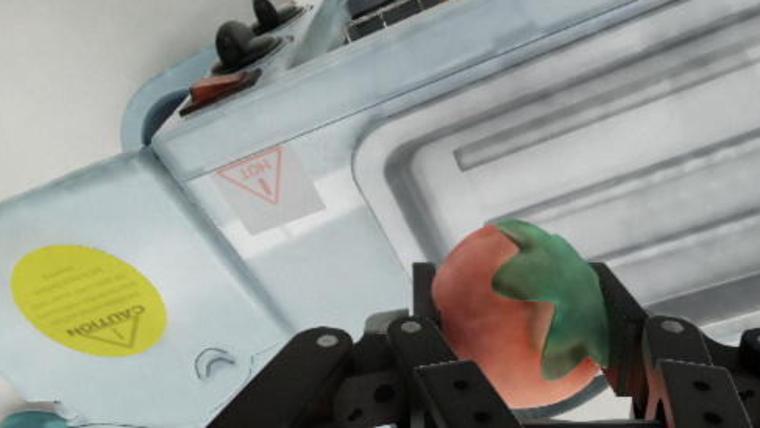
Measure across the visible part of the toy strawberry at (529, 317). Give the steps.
Real size ~ 4.9 cm
Edge pixels: (461, 240), (588, 384)
Apparent size = sqrt((588 - 461)**2 + (384 - 240)**2) = 192 px
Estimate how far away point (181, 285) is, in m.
0.227
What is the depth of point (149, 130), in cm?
36.7
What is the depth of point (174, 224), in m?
0.209
